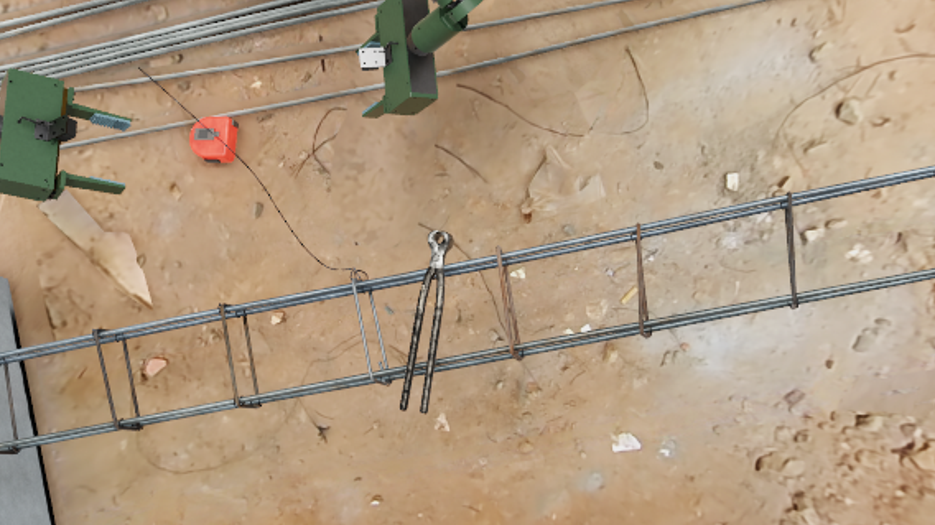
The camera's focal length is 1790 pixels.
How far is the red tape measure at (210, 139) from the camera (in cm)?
276.0
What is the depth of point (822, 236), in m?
2.551
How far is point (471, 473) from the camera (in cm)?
262.8
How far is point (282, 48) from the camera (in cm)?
282.3
